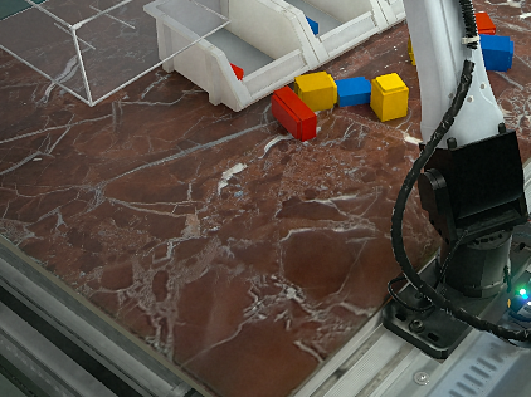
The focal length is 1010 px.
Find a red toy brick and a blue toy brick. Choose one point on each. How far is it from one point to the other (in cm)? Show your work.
Red toy brick: pixel (306, 117), depth ≈ 111.6 cm
Blue toy brick: pixel (347, 93), depth ≈ 117.8 cm
Difference across the image ≈ 5.4 cm
Depth difference = 117.8 − 111.6 = 6.2 cm
Straight-line distance = √(difference across the image² + depth difference²) = √(5.4² + 6.2²) = 8.2 cm
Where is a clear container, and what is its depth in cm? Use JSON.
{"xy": [59, 44], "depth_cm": 61.3}
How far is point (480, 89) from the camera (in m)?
0.88
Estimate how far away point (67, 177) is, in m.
1.08
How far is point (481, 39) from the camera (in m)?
1.24
